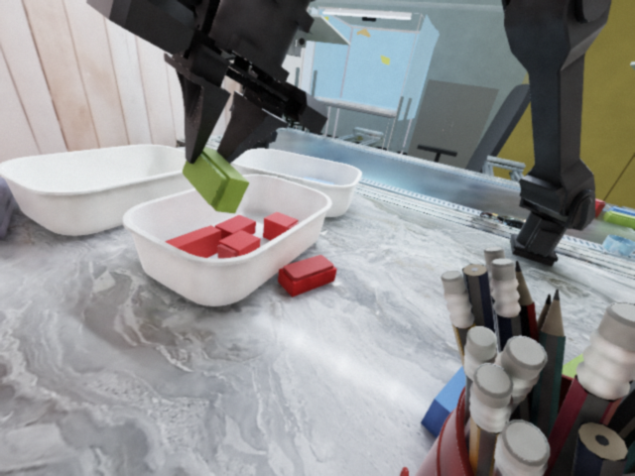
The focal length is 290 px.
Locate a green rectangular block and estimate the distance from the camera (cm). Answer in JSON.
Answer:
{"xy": [209, 176], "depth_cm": 23.6}

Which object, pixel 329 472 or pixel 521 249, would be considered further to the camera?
pixel 521 249

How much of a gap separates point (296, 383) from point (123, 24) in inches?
10.22

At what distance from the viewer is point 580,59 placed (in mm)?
314

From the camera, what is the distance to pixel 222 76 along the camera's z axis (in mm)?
209

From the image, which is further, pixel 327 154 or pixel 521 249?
pixel 327 154

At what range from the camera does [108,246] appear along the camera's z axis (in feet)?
1.172

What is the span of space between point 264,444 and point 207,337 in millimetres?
105

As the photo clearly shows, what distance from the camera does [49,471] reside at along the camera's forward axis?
0.165 metres

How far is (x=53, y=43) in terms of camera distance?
1.866 feet

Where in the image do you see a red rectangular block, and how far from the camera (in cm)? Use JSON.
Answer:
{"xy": [309, 280], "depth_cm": 32.7}

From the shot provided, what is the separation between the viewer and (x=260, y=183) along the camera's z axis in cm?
47.1

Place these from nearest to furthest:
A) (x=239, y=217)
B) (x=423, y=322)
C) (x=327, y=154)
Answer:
(x=423, y=322) < (x=239, y=217) < (x=327, y=154)

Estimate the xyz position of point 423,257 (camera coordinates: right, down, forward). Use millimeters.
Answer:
(163, 30, 444)

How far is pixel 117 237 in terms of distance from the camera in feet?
1.236

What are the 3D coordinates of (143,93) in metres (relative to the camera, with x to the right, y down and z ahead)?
(-0.453, -0.376, 0.747)

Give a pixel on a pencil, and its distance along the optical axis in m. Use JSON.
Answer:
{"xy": [478, 282], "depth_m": 0.096}

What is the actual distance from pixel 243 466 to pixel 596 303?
490 mm

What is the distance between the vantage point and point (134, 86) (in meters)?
0.724

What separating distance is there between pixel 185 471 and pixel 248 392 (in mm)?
59
